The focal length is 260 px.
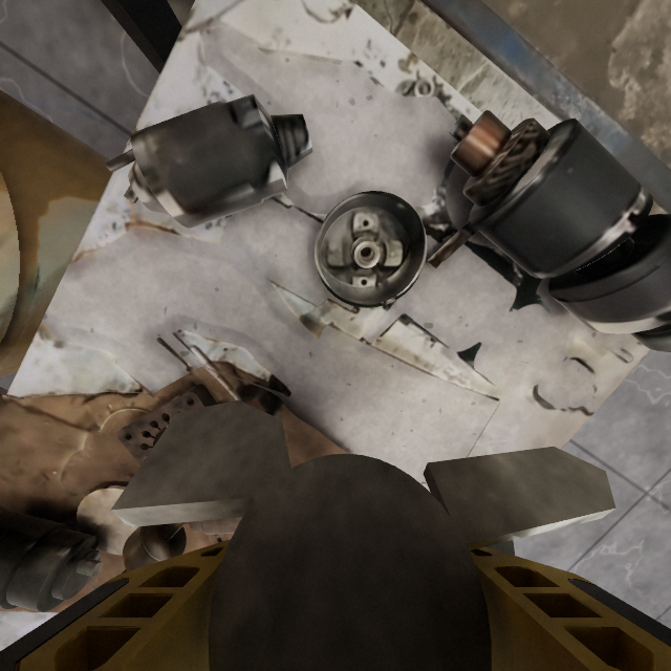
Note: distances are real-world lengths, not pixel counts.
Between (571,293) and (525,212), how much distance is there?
0.071 metres

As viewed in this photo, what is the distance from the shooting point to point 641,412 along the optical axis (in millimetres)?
749

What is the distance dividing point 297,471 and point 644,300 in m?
0.198

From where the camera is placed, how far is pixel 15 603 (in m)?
0.176

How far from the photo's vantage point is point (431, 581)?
2.77 inches

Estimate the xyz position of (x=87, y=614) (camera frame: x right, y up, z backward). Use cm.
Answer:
(-5.3, -6.0, -5.6)

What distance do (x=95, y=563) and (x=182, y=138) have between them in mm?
290

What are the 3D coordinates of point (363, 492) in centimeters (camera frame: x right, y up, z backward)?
(0.9, -5.3, -8.9)

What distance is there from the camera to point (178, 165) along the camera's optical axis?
13.0 centimetres

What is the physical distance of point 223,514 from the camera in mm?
92

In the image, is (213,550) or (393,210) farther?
(393,210)

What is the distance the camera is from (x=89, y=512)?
0.213 metres

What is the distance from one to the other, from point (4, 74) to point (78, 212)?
67.3cm

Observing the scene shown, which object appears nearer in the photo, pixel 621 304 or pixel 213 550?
pixel 213 550

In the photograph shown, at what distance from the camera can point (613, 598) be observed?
6.1 cm

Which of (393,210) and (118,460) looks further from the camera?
(118,460)

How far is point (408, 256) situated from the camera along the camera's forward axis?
186 millimetres
